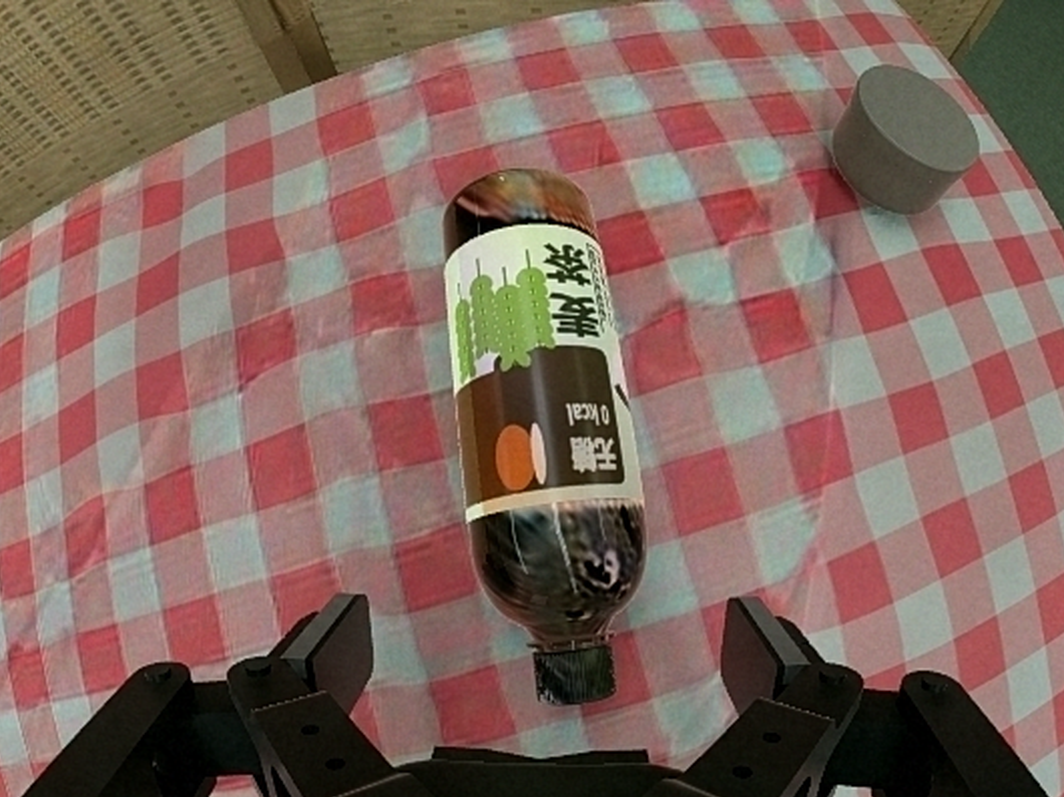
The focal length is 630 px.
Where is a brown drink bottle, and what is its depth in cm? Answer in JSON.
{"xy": [553, 280], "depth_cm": 21.3}
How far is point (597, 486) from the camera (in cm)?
20.2
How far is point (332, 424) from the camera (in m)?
0.28
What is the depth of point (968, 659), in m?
0.24
